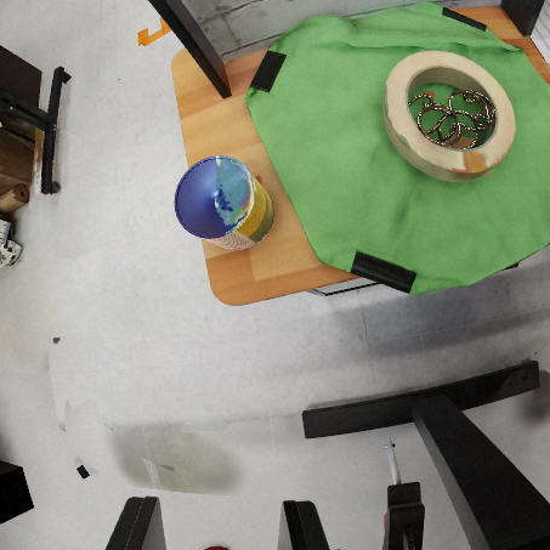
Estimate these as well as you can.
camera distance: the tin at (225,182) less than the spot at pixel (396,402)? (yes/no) yes
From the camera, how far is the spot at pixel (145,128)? 102.0 cm.
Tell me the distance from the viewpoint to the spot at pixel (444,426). 52.7 cm from the camera.
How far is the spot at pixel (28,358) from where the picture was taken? Roughly 106.1 cm.
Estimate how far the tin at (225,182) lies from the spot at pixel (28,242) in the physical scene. roughly 125.5 cm
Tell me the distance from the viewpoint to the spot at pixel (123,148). I'd say 103.3 cm.
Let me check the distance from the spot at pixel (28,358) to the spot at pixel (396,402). Best guess: 125.6 cm.
